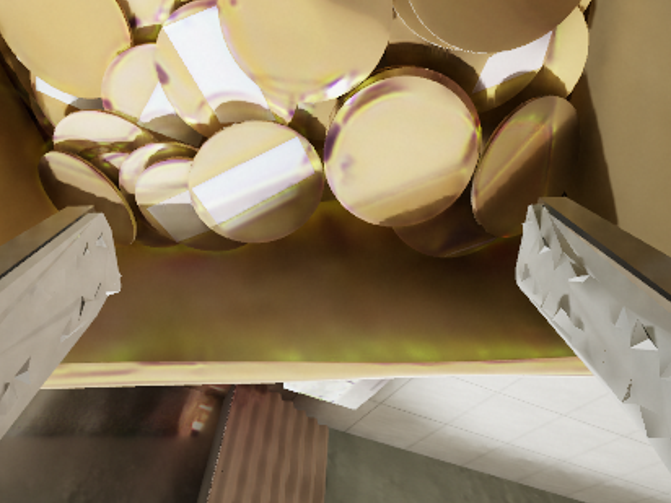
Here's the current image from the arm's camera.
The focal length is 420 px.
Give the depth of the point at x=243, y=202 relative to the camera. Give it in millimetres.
The distance from the camera to the point at x=243, y=202 comes out to 174 mm.
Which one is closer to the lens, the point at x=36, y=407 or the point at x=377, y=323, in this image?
Weighing the point at x=36, y=407 against the point at x=377, y=323 for camera distance, the nearer is the point at x=377, y=323.
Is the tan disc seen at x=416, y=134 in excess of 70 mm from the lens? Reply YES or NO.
YES
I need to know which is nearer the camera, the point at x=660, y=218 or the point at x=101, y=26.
Depth-wise, of the point at x=660, y=218 and the point at x=101, y=26, the nearer is the point at x=660, y=218.
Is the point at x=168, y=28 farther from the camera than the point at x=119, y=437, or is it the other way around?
From the camera's viewpoint, the farther of the point at x=168, y=28 and the point at x=119, y=437 is the point at x=119, y=437.
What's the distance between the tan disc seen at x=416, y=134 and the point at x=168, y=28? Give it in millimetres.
A straight line from the tan disc seen at x=416, y=134 to the point at x=168, y=28 would be 98 mm long.
